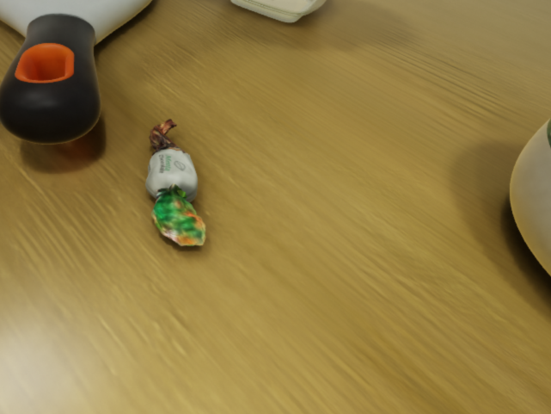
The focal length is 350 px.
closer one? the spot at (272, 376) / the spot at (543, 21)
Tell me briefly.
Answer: Going with the spot at (272, 376).
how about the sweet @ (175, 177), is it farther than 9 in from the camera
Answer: No.
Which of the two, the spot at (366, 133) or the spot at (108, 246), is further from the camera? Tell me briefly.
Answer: The farther one is the spot at (366, 133).
